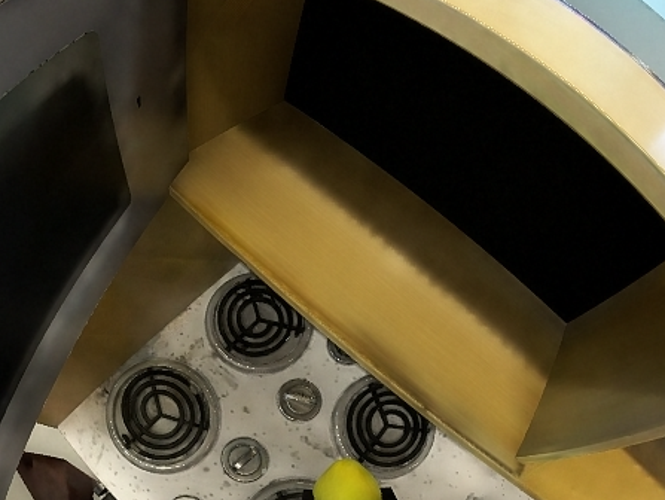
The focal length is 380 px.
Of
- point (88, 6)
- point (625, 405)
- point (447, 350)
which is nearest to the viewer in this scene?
point (88, 6)

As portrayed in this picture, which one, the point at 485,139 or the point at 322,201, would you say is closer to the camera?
the point at 485,139

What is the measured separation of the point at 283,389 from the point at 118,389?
193 millimetres

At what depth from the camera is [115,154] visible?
158mm

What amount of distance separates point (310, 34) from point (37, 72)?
0.21 m

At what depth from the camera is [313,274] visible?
0.23 metres

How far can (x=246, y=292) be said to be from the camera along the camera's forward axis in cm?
45.4

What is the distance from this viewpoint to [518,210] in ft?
0.77

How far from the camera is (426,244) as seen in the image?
10.39 inches

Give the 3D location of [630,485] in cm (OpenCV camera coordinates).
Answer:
(24.0, 18.7, 19.3)

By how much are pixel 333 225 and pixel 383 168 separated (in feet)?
0.24

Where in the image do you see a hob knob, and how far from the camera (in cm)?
[298,395], 40.2 cm

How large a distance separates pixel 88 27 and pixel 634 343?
0.986 feet

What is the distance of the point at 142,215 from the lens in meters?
0.21

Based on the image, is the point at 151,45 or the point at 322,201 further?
the point at 322,201

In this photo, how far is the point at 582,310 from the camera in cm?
24.2

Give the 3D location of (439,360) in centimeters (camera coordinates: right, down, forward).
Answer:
(6.6, 6.8, 21.8)

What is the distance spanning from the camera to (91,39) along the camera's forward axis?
0.11m
